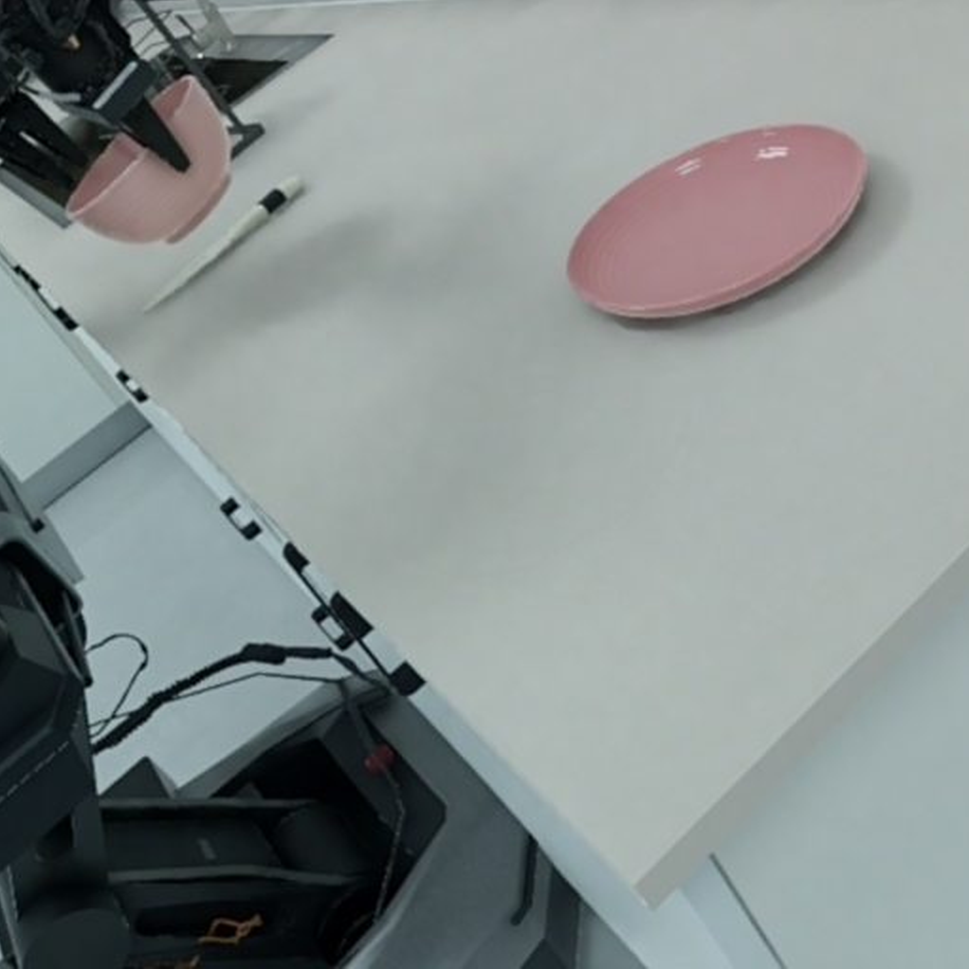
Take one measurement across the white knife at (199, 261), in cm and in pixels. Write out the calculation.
Actual span ≈ 19.7 cm
Edges: (142, 309), (301, 177)
Span in the image = √((301 − 142)² + (309 − 177)²) = 207 px
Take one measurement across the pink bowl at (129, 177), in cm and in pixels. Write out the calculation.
Actual span ≈ 13.2 cm
Edges: (101, 236), (221, 116)
Span in the image = √((221 − 101)² + (236 − 116)²) = 170 px
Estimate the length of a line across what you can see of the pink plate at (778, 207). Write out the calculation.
Actual span ≈ 17.4 cm
Edges: (568, 281), (866, 162)
Span in the image = √((866 − 568)² + (281 − 162)²) = 321 px
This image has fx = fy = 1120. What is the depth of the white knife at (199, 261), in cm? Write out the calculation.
Distance = focal length × actual span ÷ span in the image = 1120 × 19.7 ÷ 207 = 106.6 cm
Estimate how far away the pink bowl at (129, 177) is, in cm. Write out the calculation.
Distance = focal length × actual span ÷ span in the image = 1120 × 13.2 ÷ 170 = 87.0 cm
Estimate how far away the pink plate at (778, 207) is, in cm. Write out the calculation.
Distance = focal length × actual span ÷ span in the image = 1120 × 17.4 ÷ 321 = 60.7 cm
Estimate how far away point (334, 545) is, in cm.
60.8
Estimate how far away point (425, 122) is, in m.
1.069
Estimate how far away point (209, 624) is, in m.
2.082
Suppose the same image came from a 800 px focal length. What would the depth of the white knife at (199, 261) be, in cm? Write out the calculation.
Distance = focal length × actual span ÷ span in the image = 800 × 19.7 ÷ 207 = 76.1 cm
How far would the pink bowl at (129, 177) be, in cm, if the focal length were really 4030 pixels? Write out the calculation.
Distance = focal length × actual span ÷ span in the image = 4030 × 13.2 ÷ 170 = 312.9 cm
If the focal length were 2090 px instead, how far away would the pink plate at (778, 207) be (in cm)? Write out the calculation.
Distance = focal length × actual span ÷ span in the image = 2090 × 17.4 ÷ 321 = 113.3 cm
